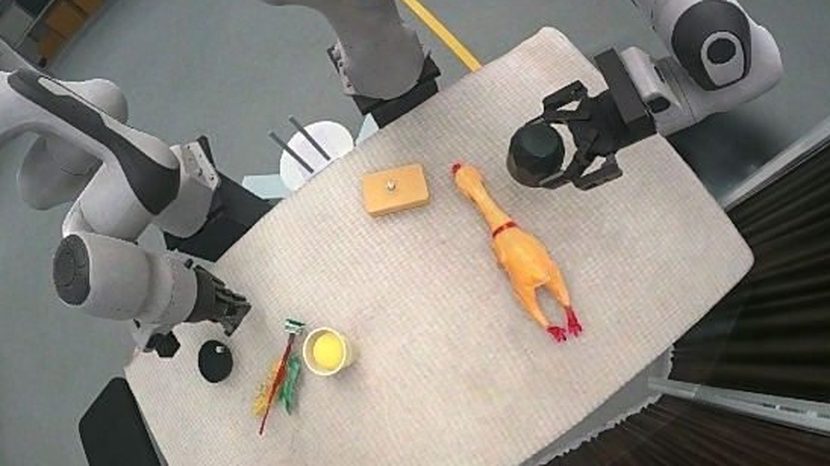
Input: Judging by the image, how wide do you think the dark faceted container at (x=527, y=156) is? Answer in a sentence.
Output: I'd put it at 69 millimetres.
Input: Which of these two is further from the camera: the chair at (x=127, y=445), the feather shuttlecock at (x=267, y=395)? Answer in a sentence.
Output: I think the chair.
Input: Which is nearer in depth, the dark faceted container at (x=527, y=156) or the white paper cup at (x=309, y=350)? Answer in a sentence.
Output: The dark faceted container is nearer.
